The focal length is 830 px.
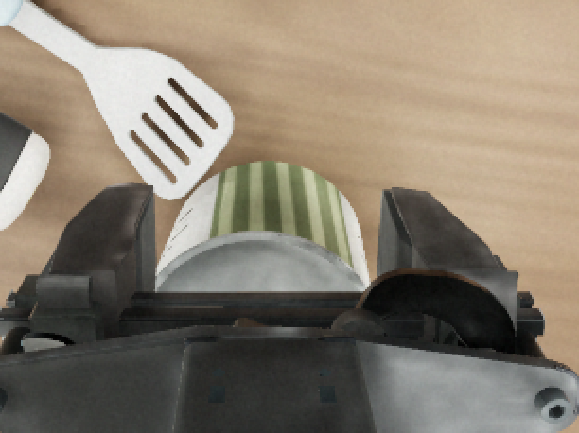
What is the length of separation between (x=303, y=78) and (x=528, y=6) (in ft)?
0.226

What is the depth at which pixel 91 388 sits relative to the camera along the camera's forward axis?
0.138m

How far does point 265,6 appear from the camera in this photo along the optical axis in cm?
23.8

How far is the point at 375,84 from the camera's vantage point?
250 mm

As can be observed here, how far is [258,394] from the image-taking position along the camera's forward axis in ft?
0.400

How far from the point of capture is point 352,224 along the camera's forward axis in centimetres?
25.4

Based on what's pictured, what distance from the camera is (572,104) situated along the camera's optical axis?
256 millimetres

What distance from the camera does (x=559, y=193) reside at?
0.270 meters

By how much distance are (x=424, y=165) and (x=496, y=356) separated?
12.9 centimetres

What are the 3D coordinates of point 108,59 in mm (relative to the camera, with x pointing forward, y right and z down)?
(239, -53, -46)

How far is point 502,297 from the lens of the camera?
0.152 m

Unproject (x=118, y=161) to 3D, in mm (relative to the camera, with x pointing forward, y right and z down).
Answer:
(258, -54, -17)

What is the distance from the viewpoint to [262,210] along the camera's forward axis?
22.6 centimetres

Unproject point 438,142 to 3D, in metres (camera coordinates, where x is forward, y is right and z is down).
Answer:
(0.260, 0.046, -0.023)
